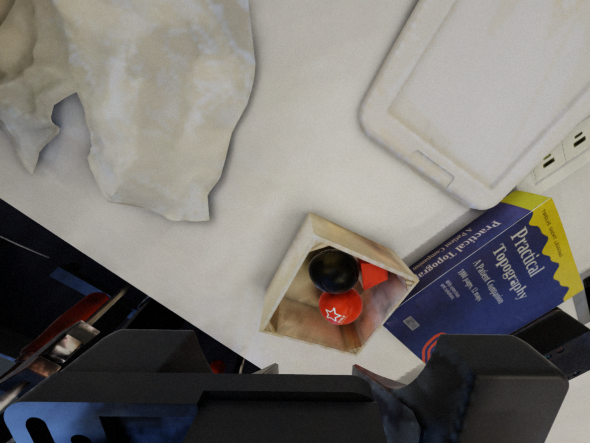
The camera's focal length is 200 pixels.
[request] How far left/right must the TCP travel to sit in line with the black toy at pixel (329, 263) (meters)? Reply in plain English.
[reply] The side-to-side move that centers the gripper on the black toy at pixel (329, 263) is 0.014m to the right.
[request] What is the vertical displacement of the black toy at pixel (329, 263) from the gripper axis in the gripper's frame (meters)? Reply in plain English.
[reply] In the wrist camera image, the vertical offset of the black toy at pixel (329, 263) from the gripper's pointing line is 0.033m up.
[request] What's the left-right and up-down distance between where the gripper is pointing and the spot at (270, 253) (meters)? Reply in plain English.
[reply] Aiming the tool tip at the spot at (270, 253) without moving forward requires 0.059m to the left and 0.029m up.
